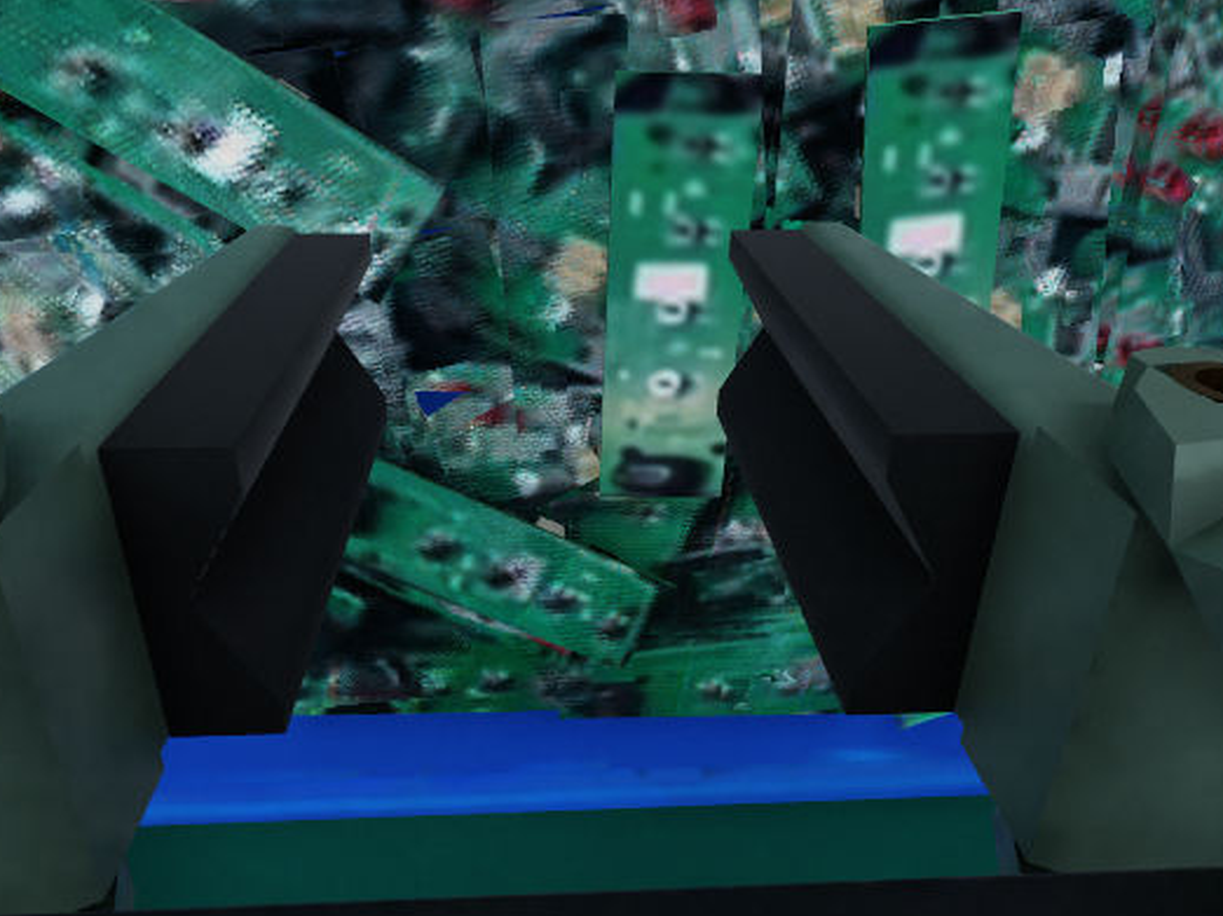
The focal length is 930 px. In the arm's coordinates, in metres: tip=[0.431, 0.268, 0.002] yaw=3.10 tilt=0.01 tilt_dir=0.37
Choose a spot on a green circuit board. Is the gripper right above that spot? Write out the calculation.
Green circuit board: pixel (685, 254)
Going straight down, the gripper lands at: (547, 180)
Offset right in the image ≈ 0.026 m
Offset up in the image ≈ -0.012 m
Image right, in the arm's axes = (cos(yaw), sin(yaw)) = (cos(3.10), sin(3.10)) = (-0.999, 0.042)
Image up, in the arm's axes = (-sin(yaw), cos(yaw)) = (-0.042, -0.999)
Move = offset right × image right + offset up × image up = 0.026 × (-0.999, 0.042) + (-0.012) × (-0.042, -0.999) = (-0.025, 0.013) m
New position = tip + move = (0.431, 0.268) + (-0.025, 0.013) = (0.406, 0.281) m
Distance to move = √((-0.025)² + 0.013²) = 0.028 m
Lined up (within 0.02 m)? 0.028 ≥ 0.02, so no
